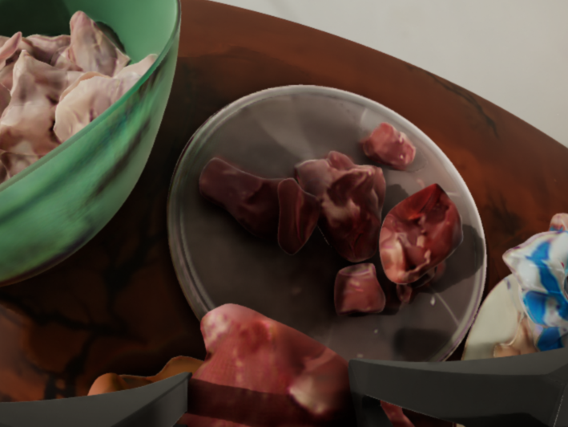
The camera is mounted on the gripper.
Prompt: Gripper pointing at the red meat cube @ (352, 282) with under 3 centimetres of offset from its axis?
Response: no

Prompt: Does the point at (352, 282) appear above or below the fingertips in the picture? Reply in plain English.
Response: The point at (352, 282) appears above the fingertips in the picture.

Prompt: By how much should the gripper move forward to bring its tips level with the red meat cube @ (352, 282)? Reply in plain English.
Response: 10.7 centimetres.

